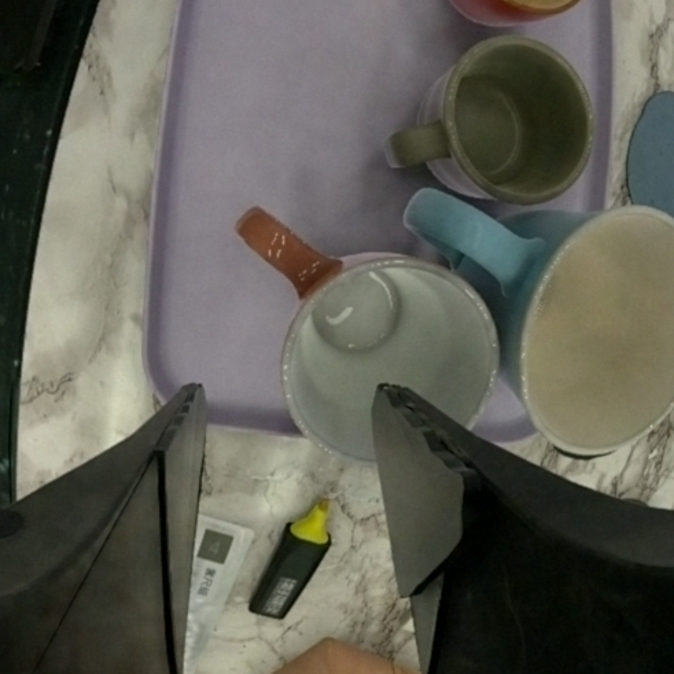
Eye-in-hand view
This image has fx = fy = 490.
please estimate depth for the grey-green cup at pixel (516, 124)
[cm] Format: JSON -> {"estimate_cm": 21.2}
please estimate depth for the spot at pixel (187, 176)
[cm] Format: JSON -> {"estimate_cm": 20.9}
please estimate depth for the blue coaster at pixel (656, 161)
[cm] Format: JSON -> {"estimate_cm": 23.1}
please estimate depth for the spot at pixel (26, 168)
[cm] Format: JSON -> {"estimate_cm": 20.0}
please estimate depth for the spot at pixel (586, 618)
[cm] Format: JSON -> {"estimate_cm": 4.2}
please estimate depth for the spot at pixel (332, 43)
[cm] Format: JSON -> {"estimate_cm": 19.8}
